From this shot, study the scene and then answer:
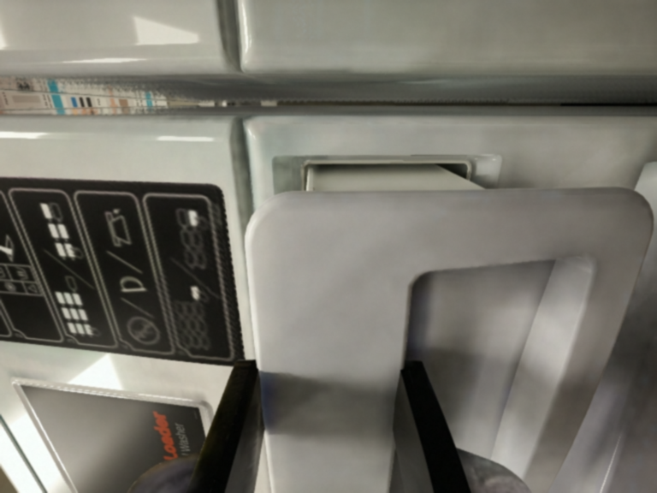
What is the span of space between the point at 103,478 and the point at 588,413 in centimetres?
33.8

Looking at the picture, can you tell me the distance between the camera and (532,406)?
96 mm

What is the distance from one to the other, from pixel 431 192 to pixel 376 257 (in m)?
0.018

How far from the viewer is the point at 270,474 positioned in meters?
0.099

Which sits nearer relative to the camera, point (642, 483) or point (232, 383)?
point (232, 383)

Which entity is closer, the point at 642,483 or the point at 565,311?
the point at 565,311

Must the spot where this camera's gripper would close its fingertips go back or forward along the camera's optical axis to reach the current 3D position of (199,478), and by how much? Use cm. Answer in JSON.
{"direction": "back", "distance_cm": 3.4}

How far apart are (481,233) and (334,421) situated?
6.3 centimetres

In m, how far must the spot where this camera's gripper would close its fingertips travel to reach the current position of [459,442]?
0.055

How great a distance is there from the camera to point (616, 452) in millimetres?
118

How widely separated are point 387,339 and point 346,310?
1.3cm

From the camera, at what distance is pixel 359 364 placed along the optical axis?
0.081 meters

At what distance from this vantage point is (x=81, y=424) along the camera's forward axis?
23.4 centimetres

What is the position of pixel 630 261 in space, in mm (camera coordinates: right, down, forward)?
(71, 4, 76)

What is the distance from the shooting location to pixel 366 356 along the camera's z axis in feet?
0.264

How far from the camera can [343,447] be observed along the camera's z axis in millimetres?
93

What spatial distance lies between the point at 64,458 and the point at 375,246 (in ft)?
1.096

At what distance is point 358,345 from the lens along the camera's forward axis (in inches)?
3.12

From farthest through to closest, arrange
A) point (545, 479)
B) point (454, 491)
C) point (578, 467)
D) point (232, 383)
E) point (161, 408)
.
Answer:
point (161, 408)
point (578, 467)
point (545, 479)
point (232, 383)
point (454, 491)

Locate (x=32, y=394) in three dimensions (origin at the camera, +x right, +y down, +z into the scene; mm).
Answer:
(-209, 104, 227)

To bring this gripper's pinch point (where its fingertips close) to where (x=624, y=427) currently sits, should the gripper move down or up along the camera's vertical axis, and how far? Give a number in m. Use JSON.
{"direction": "down", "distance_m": 0.027}

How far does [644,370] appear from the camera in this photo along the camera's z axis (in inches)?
4.68

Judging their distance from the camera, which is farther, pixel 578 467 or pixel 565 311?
pixel 578 467

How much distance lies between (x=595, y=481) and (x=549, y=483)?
3.1 cm

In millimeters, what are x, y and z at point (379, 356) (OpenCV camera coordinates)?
(13, 27, 81)

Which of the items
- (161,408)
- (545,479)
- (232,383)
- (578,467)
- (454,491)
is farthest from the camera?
(161,408)

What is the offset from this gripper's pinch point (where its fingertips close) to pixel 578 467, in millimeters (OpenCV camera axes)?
(99, 49, 36)
